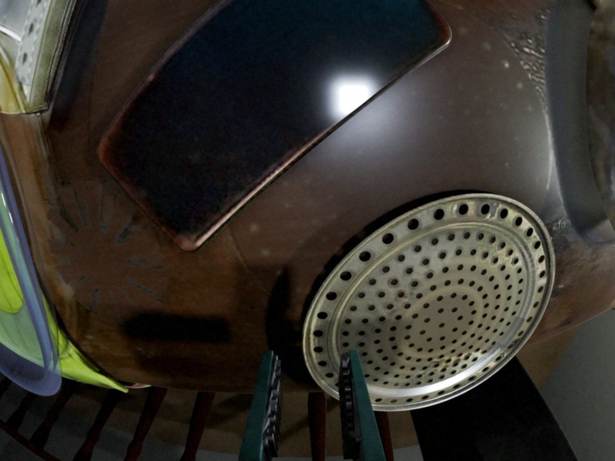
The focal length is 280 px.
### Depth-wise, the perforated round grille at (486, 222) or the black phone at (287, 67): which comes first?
the black phone

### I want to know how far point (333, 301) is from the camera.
5 inches

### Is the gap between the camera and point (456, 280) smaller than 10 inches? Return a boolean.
true

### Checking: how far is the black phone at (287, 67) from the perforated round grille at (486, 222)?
5 inches

